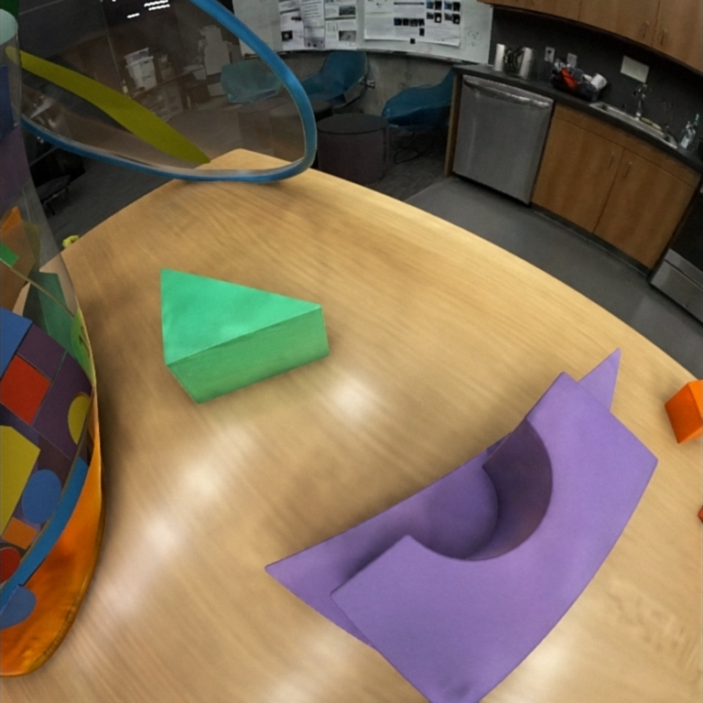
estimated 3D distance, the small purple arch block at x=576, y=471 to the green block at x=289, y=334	0.124 m.
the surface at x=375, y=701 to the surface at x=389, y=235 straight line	0.264 m.
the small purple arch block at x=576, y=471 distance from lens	0.063 m.
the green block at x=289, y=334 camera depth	0.154 m.
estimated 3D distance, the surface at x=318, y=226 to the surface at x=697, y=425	0.280 m.
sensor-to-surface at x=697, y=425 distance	0.116 m.
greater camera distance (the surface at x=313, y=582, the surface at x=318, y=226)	The surface at x=318, y=226.
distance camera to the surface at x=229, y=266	0.227 m.
